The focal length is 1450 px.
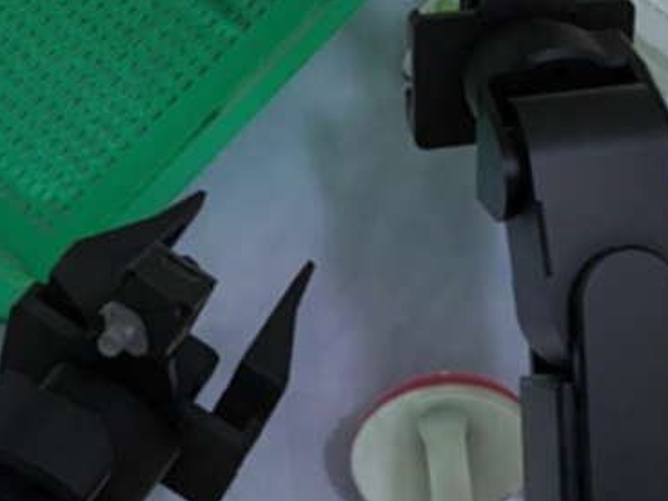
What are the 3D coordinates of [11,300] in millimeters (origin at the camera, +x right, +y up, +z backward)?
(-143, -22, -671)

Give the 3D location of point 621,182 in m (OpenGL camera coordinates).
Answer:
(0.110, 0.026, -0.546)

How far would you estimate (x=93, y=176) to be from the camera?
31.08 inches

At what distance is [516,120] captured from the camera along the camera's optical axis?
55.5 centimetres

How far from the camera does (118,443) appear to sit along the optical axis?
1.749 ft

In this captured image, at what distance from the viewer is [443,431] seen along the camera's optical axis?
0.73 meters

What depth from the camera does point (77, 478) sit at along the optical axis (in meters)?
0.51

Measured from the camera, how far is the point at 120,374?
53.5 centimetres

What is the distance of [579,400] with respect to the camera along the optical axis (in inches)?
20.97

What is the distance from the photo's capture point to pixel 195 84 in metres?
0.80

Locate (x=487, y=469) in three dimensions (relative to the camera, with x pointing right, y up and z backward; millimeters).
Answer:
(79, -112, -748)

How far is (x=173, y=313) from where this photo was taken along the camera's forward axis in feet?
1.56
